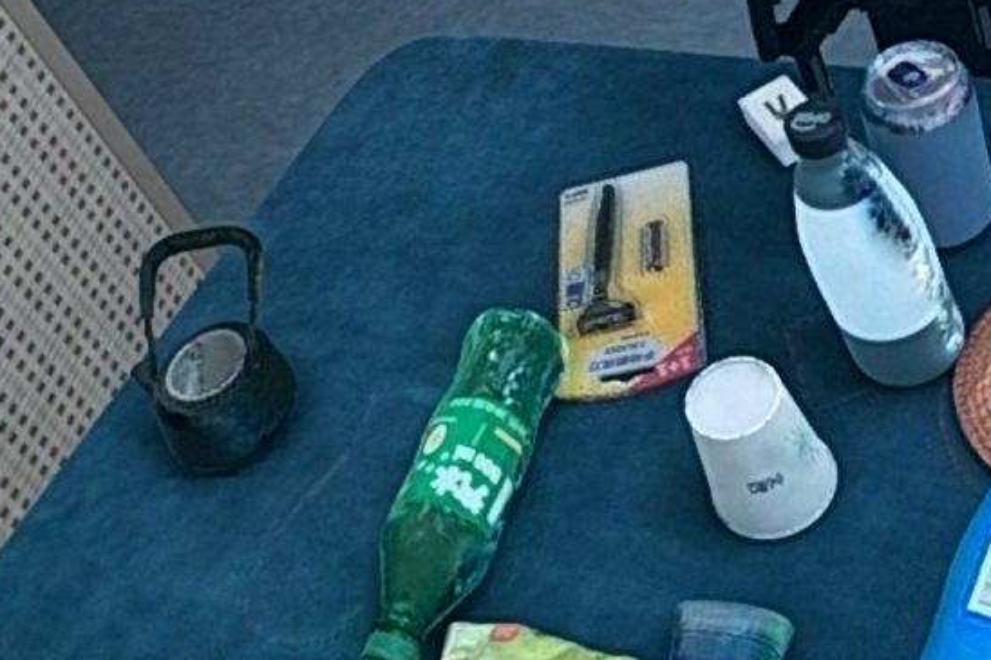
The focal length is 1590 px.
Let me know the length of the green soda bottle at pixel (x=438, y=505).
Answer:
approx. 8.1 inches
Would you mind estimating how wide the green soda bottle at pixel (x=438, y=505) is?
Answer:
approx. 2.4 inches
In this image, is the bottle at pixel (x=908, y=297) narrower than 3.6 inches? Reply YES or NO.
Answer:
YES
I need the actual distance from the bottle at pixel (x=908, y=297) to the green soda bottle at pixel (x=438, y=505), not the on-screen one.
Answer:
approx. 11.2 inches
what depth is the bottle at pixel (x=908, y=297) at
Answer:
approx. 33.7 inches
